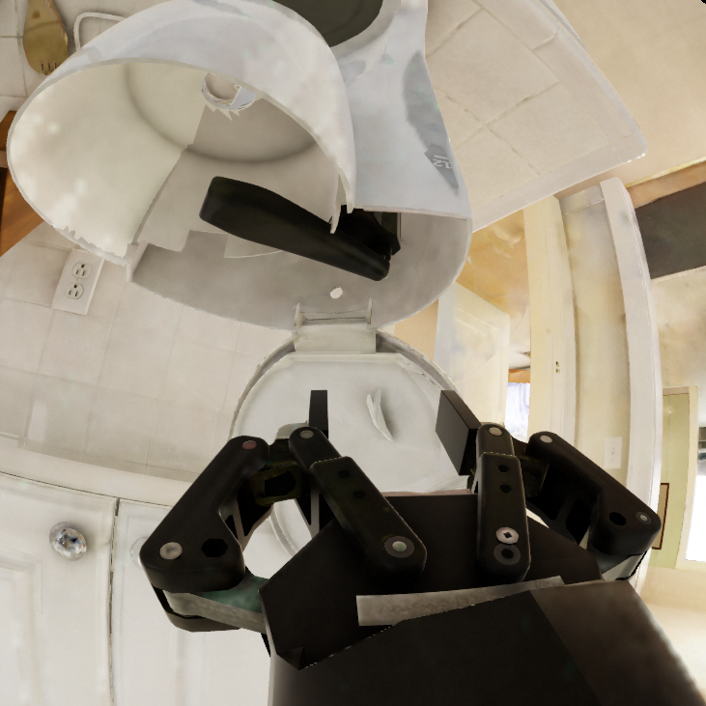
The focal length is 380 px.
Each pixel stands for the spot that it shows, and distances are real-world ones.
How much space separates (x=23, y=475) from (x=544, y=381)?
4.911 ft

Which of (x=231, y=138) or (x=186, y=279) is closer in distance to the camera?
(x=231, y=138)

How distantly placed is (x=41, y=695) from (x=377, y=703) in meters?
0.44

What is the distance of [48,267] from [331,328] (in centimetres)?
57.3

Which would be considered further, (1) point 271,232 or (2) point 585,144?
(2) point 585,144

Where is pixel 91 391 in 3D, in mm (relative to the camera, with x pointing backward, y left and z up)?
(-515, 423, -49)

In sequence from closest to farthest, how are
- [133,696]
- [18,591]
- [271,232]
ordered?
[271,232], [18,591], [133,696]

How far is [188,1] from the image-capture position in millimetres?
87

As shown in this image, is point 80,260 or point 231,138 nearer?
point 231,138

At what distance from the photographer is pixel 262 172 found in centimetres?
21.6

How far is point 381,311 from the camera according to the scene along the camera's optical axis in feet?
0.82

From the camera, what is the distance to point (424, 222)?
0.22 metres

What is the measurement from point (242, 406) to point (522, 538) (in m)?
0.27

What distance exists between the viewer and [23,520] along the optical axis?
21.6cm

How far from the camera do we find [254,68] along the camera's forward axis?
0.08m

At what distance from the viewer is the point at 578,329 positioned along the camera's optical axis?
136.8 cm

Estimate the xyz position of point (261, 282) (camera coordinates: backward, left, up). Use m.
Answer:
(-0.284, 0.069, 0.055)

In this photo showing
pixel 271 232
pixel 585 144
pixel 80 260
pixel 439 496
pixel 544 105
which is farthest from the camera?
pixel 80 260

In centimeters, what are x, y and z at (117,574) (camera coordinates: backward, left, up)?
(-25.2, 21.1, -19.1)

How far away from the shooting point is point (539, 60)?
278 mm

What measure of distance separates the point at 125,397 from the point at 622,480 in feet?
4.73

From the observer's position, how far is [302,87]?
9.6 cm

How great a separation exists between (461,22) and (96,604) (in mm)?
634
